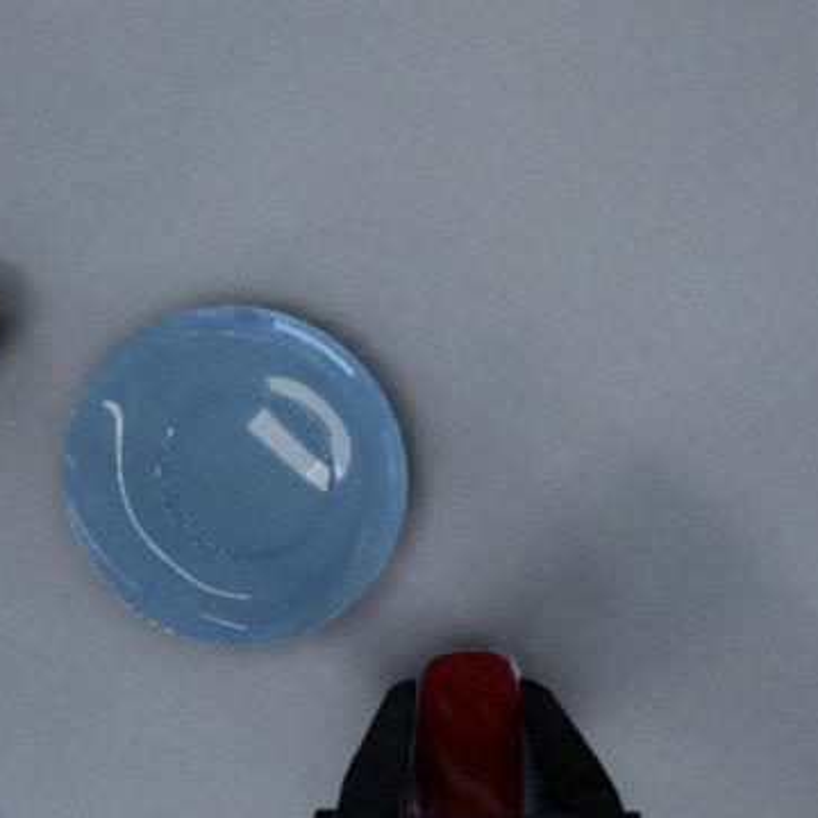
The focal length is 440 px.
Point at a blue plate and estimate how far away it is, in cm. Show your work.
Location: (282, 487)
Opposite edges: (61, 474), (406, 474)
Span in the image = 406 - 61 = 345 px
Actual span ≈ 9.4 cm
Depth = focal length × actual span / span in the image = 440 × 9.4 / 345 = 12.0 cm
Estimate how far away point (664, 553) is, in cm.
13.1
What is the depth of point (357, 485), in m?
0.126
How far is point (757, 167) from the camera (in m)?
0.124
